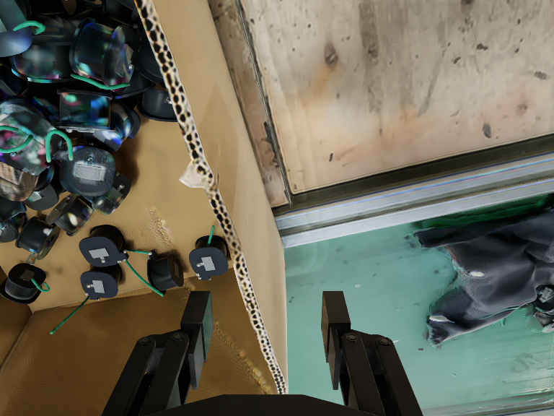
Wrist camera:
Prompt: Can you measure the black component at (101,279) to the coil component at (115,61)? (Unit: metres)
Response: That's roughly 0.243 m.

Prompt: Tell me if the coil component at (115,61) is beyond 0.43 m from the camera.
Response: no

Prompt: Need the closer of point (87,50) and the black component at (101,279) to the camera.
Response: That would be point (87,50).

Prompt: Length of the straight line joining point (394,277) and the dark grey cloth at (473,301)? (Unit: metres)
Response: About 0.087 m apart.

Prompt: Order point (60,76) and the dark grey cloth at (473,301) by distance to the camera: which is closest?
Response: Point (60,76) is the nearer one.

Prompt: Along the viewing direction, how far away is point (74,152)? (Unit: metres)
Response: Roughly 0.286 m from the viewpoint.

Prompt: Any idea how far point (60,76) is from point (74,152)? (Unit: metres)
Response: It comes to 0.068 m.

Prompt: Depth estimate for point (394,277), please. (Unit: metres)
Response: It's 0.491 m away.

